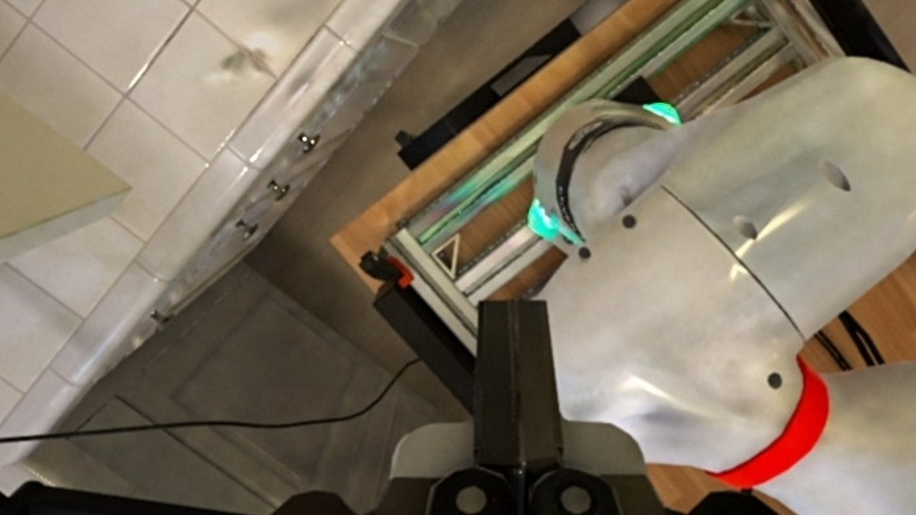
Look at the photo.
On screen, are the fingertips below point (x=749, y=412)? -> no
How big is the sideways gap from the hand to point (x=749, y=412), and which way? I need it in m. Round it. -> right by 0.11m
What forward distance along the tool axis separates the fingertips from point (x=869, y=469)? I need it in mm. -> approximately 86mm
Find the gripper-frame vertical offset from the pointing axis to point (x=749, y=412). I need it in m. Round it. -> down by 0.14m
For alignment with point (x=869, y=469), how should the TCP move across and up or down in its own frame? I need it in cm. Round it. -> right by 16cm / down by 16cm
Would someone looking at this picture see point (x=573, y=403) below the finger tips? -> yes
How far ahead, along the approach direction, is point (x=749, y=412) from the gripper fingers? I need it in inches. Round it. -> approximately 4in
